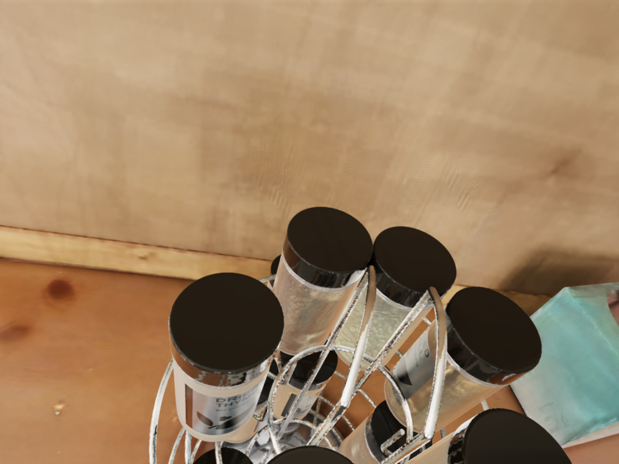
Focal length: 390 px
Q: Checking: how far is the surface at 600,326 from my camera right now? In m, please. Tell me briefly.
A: Approximately 0.337 meters.
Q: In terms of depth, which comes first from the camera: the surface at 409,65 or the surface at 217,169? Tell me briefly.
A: Pretty sure it's the surface at 409,65.
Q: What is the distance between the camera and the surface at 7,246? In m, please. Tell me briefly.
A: Estimated at 0.387 meters.
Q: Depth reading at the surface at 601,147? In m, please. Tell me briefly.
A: Depth: 0.333 meters.
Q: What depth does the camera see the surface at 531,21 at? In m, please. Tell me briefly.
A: 0.264 meters or so.
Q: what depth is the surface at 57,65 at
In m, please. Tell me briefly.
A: The camera is 0.275 meters from the surface at 57,65.
